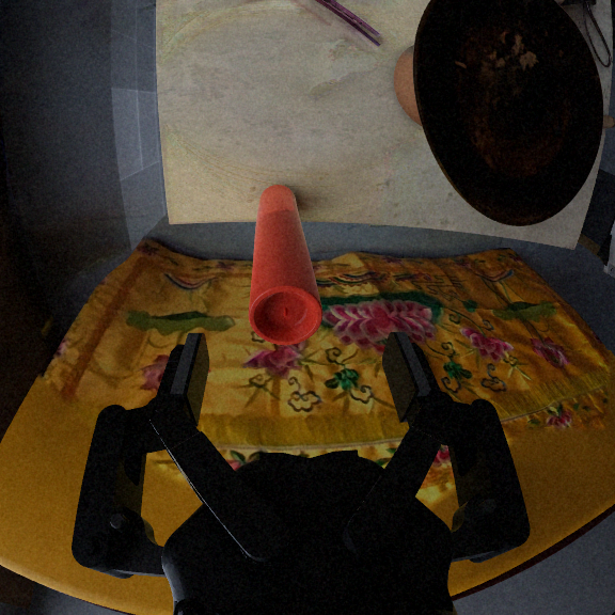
- the black shallow dish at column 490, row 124 horizontal side vs hand: right
- left/right shift for the point at column 396, row 421: right: 16.4 cm
- the red candle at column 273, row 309 horizontal side vs hand: left
- the point at column 308, row 406 horizontal offset from tool tip: right: 3.7 cm
